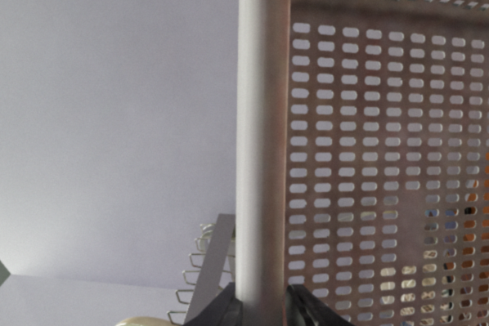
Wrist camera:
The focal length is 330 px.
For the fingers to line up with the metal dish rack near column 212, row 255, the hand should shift 6.7 cm to the left.
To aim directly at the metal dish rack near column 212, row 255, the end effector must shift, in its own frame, down.
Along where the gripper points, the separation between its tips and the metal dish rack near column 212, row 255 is 24.0 cm.
